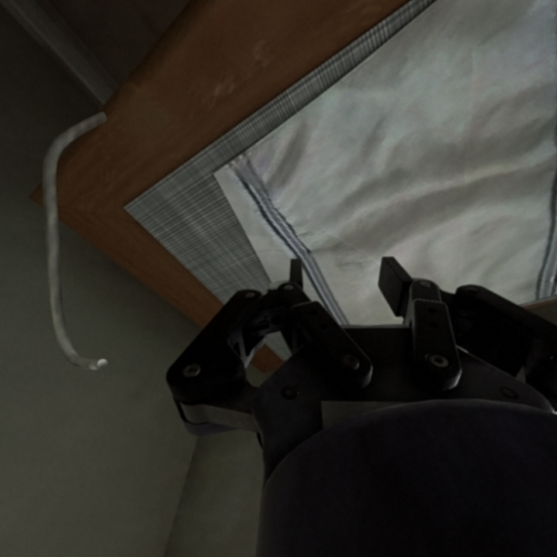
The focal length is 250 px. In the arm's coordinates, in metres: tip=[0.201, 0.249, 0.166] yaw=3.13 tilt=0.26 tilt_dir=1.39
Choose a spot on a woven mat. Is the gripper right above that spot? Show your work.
Woven mat: at (217, 237)
Going straight down, the gripper lands at: (331, 200)
Gap right in the image ≈ -0.122 m
Gap up in the image ≈ -0.044 m
Image right, in the arm's axes = (cos(yaw), sin(yaw)) = (cos(3.13), sin(3.13)) = (-1.000, 0.012)
Image up, in the arm's axes = (-sin(yaw), cos(yaw)) = (-0.012, -1.000)
Move = gap right * image right + gap up * image up = -0.122 * (-1.000, 0.012) + (-0.044) * (-0.012, -1.000) = (0.123, 0.043) m
New position = tip + move = (0.201, 0.249) + (0.123, 0.043) = (0.324, 0.292) m
Distance to move = sqrt(0.123^2 + 0.043^2) = 0.130 m
Lined up (within 0.02 m)? 0.130 >= 0.02, so no
